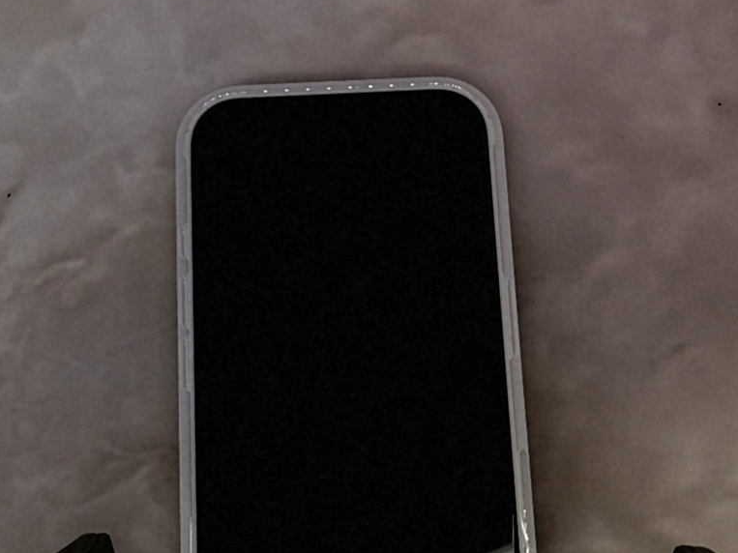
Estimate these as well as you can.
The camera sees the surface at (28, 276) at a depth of 136 millimeters.
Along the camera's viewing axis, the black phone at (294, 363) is 123 millimeters out.
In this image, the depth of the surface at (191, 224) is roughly 127 millimeters.
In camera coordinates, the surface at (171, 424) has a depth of 132 millimeters.
